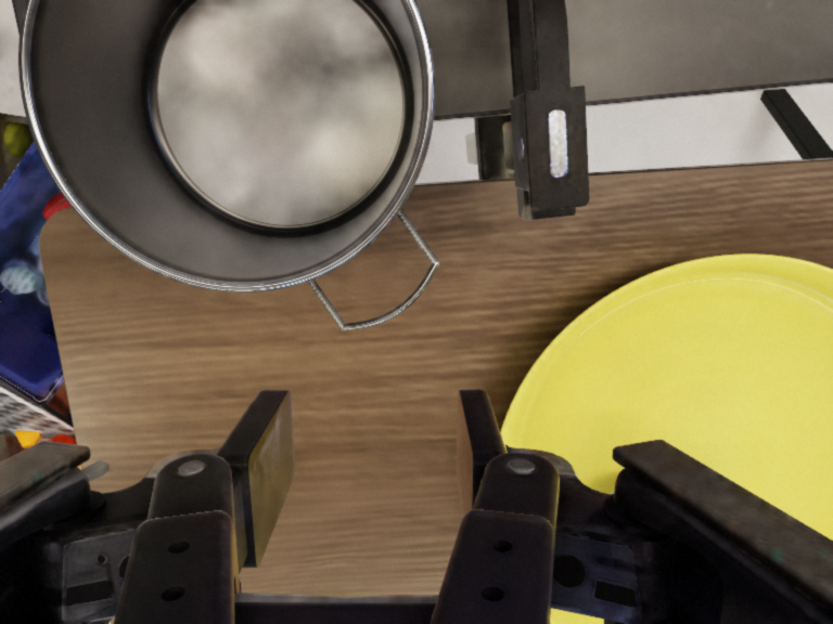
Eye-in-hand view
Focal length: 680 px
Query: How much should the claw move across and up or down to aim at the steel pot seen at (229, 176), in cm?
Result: 5.3 centimetres to the left; 5.3 centimetres up
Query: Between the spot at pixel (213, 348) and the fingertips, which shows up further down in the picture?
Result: the fingertips
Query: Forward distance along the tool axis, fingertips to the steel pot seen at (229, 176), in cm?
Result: around 8.6 centimetres
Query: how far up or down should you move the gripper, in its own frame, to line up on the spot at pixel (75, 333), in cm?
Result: 1.1 centimetres down
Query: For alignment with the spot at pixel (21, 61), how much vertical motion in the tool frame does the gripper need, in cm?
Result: 8.2 centimetres up
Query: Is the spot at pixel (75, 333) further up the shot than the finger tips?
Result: yes
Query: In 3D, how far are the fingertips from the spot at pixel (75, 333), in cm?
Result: around 17.3 centimetres
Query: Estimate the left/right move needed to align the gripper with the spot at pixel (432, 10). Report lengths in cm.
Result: 1.5 centimetres to the right
